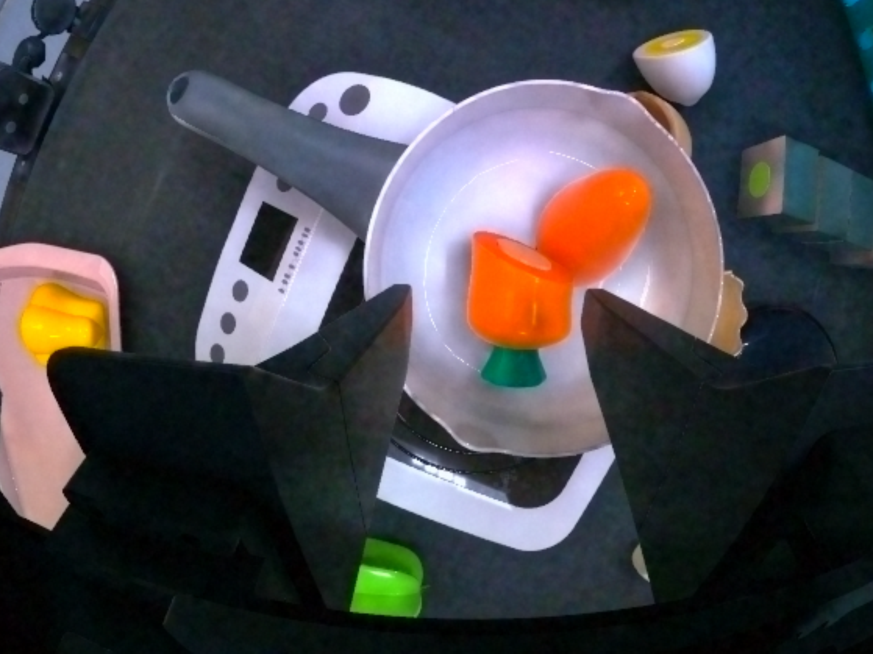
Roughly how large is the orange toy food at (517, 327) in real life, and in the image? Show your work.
Real size ≈ 4.6 cm
Endpoints: (512, 386), (525, 245)
Size in the image = √((525 − 512)² + (386 − 245)²) = 142 px
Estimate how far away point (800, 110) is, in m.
0.201
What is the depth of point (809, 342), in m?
0.191
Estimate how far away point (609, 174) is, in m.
0.131
